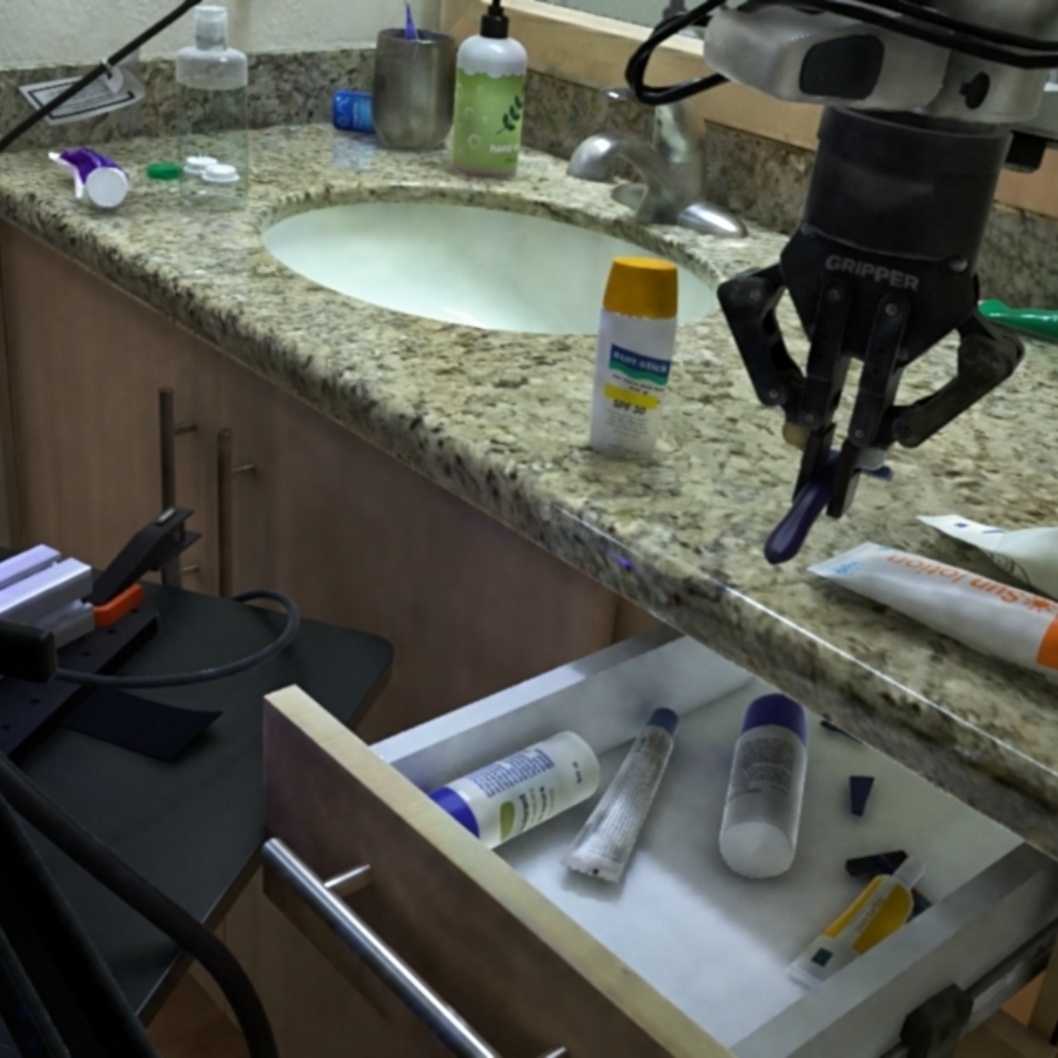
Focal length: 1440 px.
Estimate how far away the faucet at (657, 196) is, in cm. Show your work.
Physical span ≈ 5.9 cm
Opposite edges: (652, 223), (666, 157)
Span in pixels = sqrt((666 - 652)^2 + (223 - 157)^2) = 67 px
Depth = focal length * physical span / span in pixels = 1440 * 5.9 / 67 = 126.8 cm
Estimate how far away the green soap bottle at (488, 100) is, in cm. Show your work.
Physical span ≈ 12.7 cm
Opposite edges: (483, 177), (493, 40)
Span in pixels = sqrt((493 - 483)^2 + (177 - 40)^2) = 137 px
Depth = focal length * physical span / span in pixels = 1440 * 12.7 / 137 = 133.5 cm
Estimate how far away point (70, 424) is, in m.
1.340
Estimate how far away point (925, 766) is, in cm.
63.4
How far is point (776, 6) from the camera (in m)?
0.531
